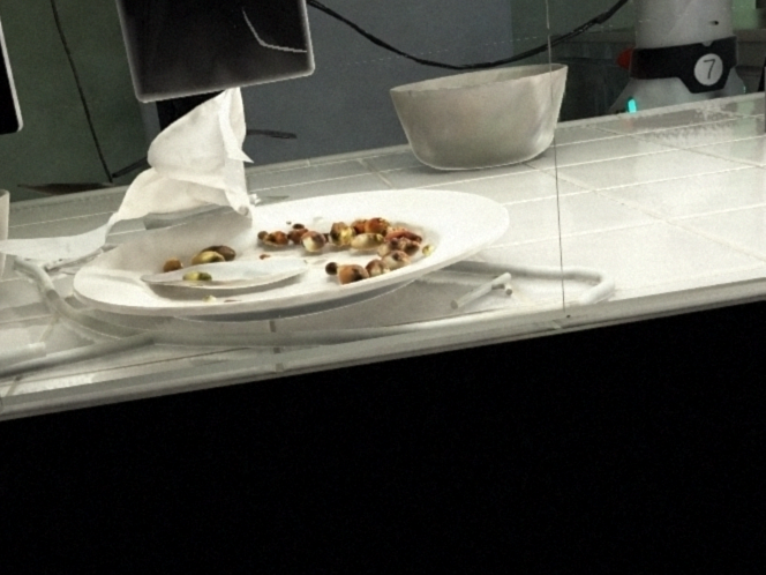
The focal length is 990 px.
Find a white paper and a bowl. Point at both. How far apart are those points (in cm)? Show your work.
White paper: pixel (203, 141), depth ≈ 47.7 cm
Bowl: pixel (478, 113), depth ≈ 75.3 cm
Difference in the image plane ≈ 19.5 cm
Depth difference = 75.3 - 47.7 = 27.6 cm
Straight-line distance = sqrt(difference in the image plane^2 + depth difference^2) = sqrt(19.5^2 + 27.6^2) = 33.8 cm
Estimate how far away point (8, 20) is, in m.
2.784
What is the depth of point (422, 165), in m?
0.852
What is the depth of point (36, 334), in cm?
48.8
